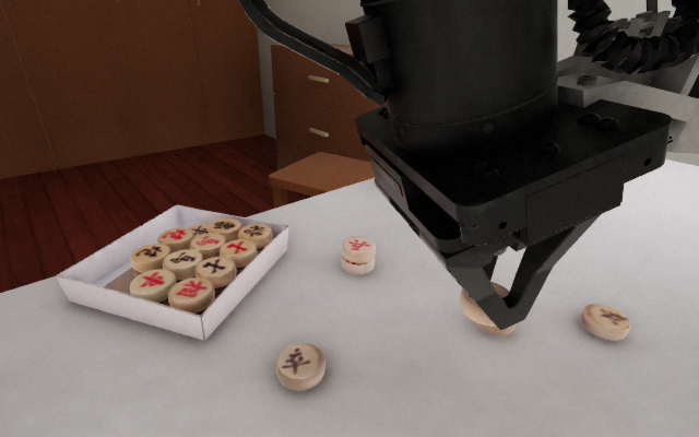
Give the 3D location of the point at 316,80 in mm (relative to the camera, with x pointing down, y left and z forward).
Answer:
(-669, 161, 1827)

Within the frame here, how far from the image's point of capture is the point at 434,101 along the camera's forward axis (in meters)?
0.11

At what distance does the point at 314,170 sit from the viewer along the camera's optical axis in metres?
1.29

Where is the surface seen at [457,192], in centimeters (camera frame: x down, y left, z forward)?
(-0.7, -2.9, 10.2)

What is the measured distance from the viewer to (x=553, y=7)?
0.10 metres

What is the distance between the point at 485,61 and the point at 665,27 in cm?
9.7

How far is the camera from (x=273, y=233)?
1.042 ft

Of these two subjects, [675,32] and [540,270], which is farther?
[540,270]

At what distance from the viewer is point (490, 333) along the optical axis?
24.0cm

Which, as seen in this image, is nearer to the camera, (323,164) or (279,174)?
(279,174)

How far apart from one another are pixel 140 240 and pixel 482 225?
290 mm

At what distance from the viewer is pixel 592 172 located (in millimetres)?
99

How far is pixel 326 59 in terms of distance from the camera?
12.1cm

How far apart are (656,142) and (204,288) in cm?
22.8

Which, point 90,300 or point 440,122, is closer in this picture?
point 440,122

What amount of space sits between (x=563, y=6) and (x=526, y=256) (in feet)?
5.29

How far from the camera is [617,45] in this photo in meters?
0.11
